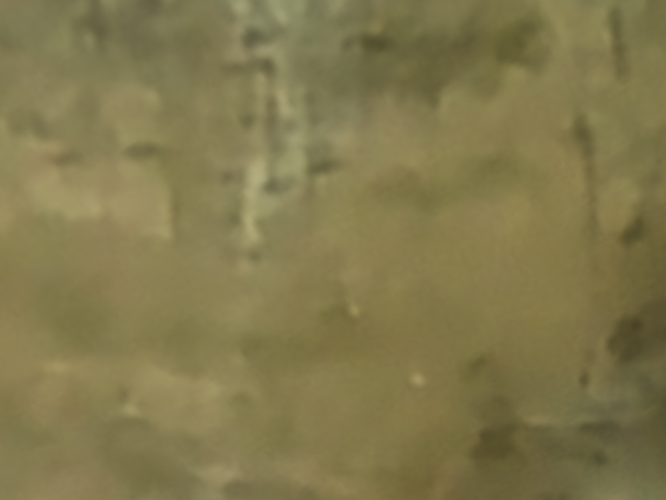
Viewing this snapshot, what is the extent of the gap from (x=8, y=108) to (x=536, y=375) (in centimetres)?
4.7

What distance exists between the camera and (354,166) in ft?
0.159

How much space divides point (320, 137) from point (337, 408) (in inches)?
0.91

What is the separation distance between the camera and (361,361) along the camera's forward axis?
5.3 centimetres

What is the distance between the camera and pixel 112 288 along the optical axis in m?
0.049

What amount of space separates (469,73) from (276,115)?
1.5 cm

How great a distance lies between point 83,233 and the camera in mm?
48

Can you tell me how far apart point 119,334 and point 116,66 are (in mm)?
21

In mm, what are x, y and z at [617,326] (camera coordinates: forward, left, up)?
(55, -25, -7)

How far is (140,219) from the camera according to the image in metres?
0.048

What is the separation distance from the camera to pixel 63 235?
0.157 ft

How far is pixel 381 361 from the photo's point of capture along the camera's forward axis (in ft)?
0.175

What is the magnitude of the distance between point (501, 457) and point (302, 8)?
42 mm

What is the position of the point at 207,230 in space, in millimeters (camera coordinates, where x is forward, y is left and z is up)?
(49, 10, 2)

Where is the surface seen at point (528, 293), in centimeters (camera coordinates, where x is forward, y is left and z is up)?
(5.3, -1.7, -0.4)

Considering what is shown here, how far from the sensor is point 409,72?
47 millimetres

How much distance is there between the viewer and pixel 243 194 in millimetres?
48
